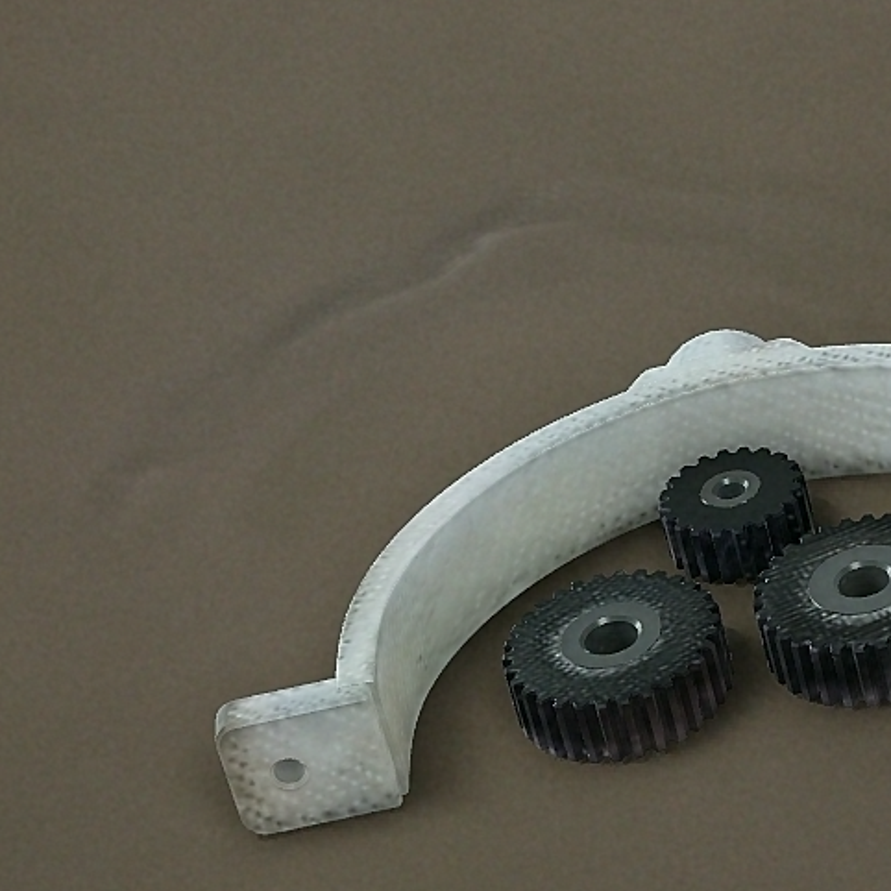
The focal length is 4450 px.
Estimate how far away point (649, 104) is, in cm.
78.6
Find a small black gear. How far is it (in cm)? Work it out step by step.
Pixel: (736, 507)
Opposite edges: (663, 533), (809, 497)
Size in the image = √((809 - 663)² + (533 - 497)²) = 150 px
True size ≈ 2.2 cm
Depth = focal length × true size / size in the image = 4450 × 2.2 / 150 = 65.3 cm
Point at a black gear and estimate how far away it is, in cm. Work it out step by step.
Pixel: (585, 675)
Opposite edges: (511, 695), (726, 637)
Size in the image = √((726 - 511)² + (695 - 637)²) = 223 px
True size ≈ 3.2 cm
Depth = focal length × true size / size in the image = 4450 × 3.2 / 223 = 63.9 cm
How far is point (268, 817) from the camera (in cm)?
63.1
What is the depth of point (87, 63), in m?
0.839
